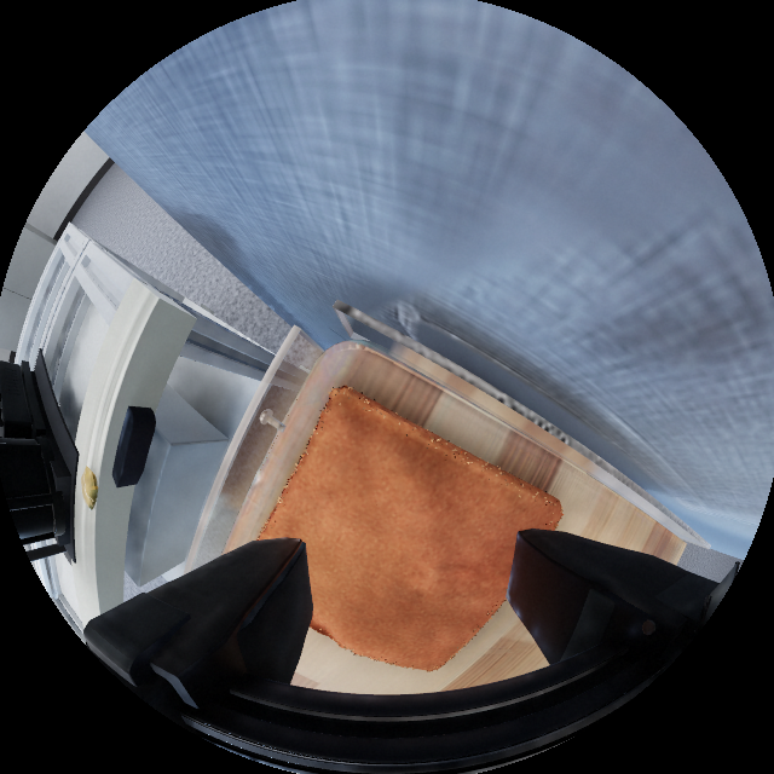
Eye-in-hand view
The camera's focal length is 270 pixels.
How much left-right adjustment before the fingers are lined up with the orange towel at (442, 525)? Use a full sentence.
To be in line with the orange towel at (442, 525), the fingertips should slide 12 mm to the right.
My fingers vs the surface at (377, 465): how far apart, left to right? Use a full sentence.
To line the gripper up with the surface at (377, 465), it needs to move 10 mm to the left.
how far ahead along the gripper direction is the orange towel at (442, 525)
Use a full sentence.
The approach depth from the fingertips to the orange towel at (442, 525) is about 30 mm.
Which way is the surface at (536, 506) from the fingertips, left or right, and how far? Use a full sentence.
Seen from the wrist camera, the surface at (536, 506) is offset from the fingertips by 49 mm to the right.
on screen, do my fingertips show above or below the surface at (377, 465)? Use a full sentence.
In the frame, the fingertips are below the surface at (377, 465).
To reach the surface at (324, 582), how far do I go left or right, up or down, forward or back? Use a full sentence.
To touch the surface at (324, 582), the robot must shift its gripper 30 mm to the left, 24 mm down and 32 mm forward.
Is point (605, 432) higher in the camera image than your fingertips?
Yes.
